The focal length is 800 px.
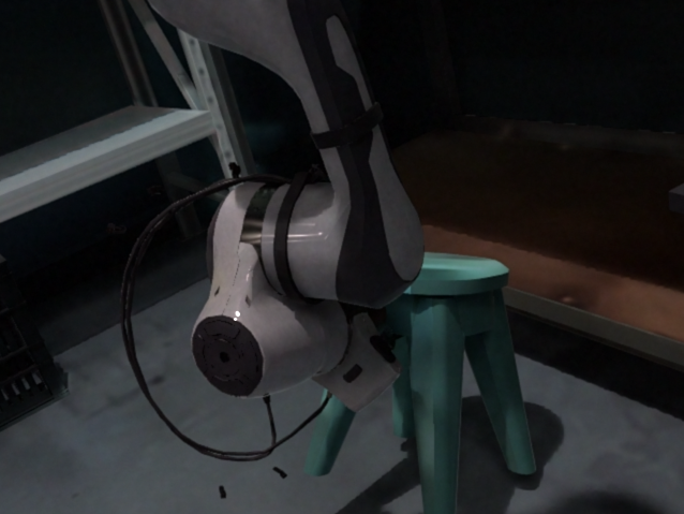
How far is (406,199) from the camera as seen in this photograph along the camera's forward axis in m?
0.62

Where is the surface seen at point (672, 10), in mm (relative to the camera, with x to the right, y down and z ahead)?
(613, -457, 1500)

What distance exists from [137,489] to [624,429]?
70.8 cm

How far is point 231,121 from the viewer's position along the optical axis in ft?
5.47

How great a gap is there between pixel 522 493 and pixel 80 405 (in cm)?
85.0

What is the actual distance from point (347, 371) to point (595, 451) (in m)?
0.46

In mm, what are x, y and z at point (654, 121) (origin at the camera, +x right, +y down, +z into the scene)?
(633, -273, 1633)

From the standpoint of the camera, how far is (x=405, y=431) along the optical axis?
1.10 m

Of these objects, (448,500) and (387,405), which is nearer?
(448,500)

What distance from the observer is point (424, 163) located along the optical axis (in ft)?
6.00

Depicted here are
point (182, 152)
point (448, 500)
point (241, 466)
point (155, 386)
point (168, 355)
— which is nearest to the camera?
point (448, 500)

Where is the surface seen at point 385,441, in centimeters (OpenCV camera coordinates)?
(6.3, 26.9, 115.9)

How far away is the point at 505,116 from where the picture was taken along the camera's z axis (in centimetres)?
194.6

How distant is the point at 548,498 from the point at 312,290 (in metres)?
0.52

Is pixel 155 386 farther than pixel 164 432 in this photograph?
Yes

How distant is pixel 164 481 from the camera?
1200 millimetres

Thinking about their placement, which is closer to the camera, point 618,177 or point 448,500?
point 448,500

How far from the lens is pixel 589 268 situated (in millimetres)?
1223

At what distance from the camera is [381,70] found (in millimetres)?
2235

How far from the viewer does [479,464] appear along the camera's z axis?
1068mm

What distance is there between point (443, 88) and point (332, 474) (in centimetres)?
113.2

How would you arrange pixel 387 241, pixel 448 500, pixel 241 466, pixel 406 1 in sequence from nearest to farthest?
1. pixel 387 241
2. pixel 448 500
3. pixel 241 466
4. pixel 406 1

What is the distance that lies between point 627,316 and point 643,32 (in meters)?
0.73
